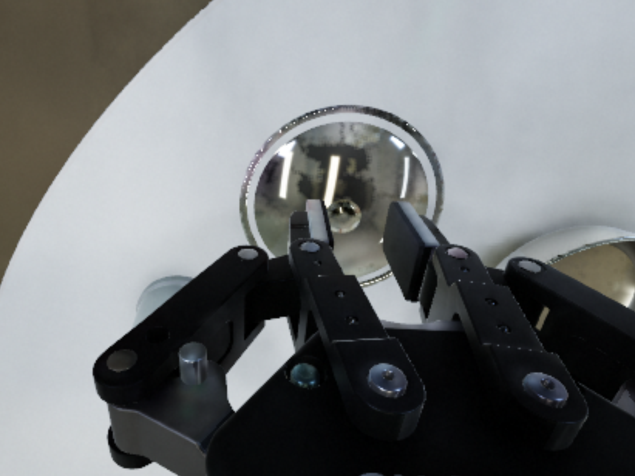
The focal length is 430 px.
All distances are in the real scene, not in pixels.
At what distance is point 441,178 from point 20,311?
8.68 inches

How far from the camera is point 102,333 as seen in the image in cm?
22.0

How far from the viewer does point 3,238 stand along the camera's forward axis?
37.67 inches

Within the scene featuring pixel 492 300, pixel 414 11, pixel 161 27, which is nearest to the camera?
pixel 492 300

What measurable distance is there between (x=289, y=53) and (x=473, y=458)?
0.144 m

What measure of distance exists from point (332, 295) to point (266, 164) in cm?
10.1

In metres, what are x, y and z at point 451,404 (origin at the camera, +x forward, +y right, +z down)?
(0.083, 0.024, 0.031)

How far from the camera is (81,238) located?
0.631ft

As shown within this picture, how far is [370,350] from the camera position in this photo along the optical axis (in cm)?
8.0

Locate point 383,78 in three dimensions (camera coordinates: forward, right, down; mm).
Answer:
(171, 25, -62)

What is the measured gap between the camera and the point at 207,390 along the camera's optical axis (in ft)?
0.269

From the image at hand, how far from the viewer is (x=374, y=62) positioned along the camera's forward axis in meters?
0.168

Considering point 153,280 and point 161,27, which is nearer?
point 153,280

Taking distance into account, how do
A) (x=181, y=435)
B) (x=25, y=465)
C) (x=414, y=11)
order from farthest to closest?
(x=25, y=465), (x=414, y=11), (x=181, y=435)

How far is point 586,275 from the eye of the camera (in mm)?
224

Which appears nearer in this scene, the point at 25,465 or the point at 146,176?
the point at 146,176

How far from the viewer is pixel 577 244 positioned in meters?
0.189

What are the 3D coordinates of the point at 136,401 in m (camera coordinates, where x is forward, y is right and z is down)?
(0.076, -0.034, 0.030)

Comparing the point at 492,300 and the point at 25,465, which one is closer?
the point at 492,300

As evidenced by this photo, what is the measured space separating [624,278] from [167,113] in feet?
0.744

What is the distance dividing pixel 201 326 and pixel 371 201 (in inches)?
4.49

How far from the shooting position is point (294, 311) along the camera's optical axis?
0.411 feet

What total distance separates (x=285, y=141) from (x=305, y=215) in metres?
0.041
